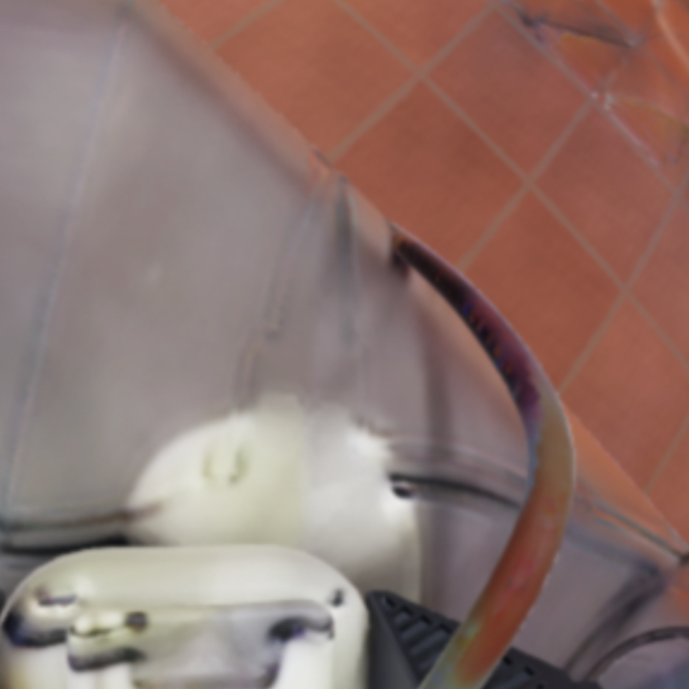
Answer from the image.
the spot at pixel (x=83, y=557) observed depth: 11.3 centimetres.
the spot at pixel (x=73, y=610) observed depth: 10.2 centimetres.
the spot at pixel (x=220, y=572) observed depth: 11.4 centimetres.
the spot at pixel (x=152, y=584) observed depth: 10.8 centimetres.
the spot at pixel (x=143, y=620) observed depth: 10.2 centimetres.
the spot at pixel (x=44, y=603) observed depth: 10.2 centimetres.
